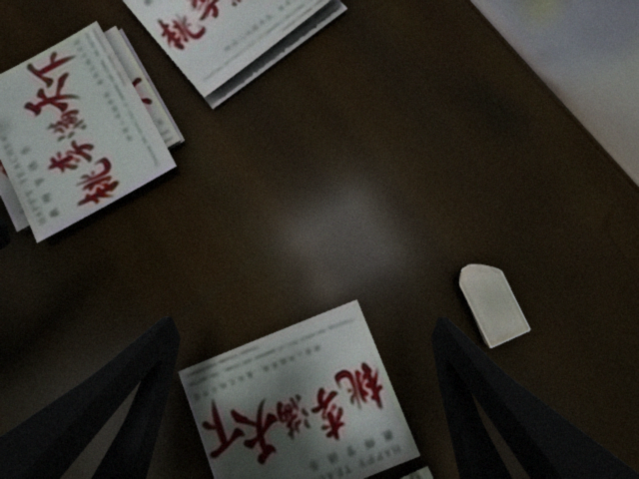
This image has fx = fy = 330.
Query: Is the white eraser @ (488, 291) less than 30 centimetres away from where the picture was taken?
Result: yep
Query: Estimate how far from the lens the white greeting card @ (333, 416) is.
Result: 18.6 centimetres
Query: Roughly how far is the white greeting card @ (333, 416) from the white eraser @ (488, 291) in the actual scene?
Result: 11.2 centimetres
Query: Is distance camera to the point at (199, 303) smaller than 38 centimetres?
Result: yep
Query: Where along the depth axis is the point at (305, 260), counting from the camera?
Result: 19.9 centimetres
Query: What's the camera depth reading for the point at (385, 338)?
Result: 19.3 centimetres
Query: Where along the depth axis is the point at (306, 152), counting from the camera?
Result: 20.8 centimetres
